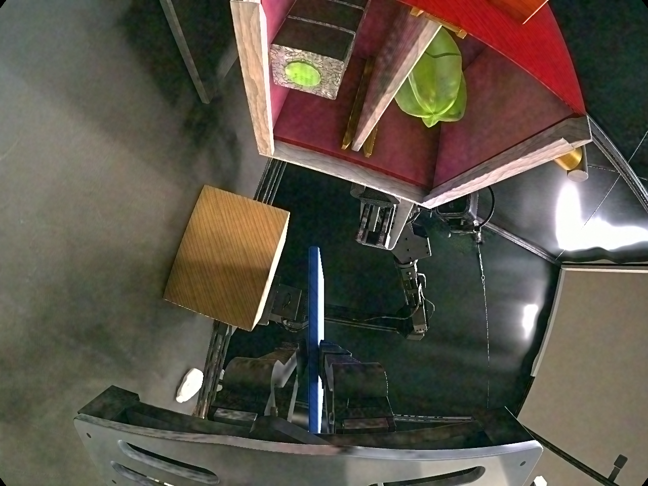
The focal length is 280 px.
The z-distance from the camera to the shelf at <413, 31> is 0.088m.
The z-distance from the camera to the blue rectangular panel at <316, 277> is 0.161m.
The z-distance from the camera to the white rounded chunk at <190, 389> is 0.377m.
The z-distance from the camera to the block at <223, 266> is 0.262m.
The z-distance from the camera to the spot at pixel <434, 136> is 0.211m.
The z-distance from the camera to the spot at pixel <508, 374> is 0.891m.
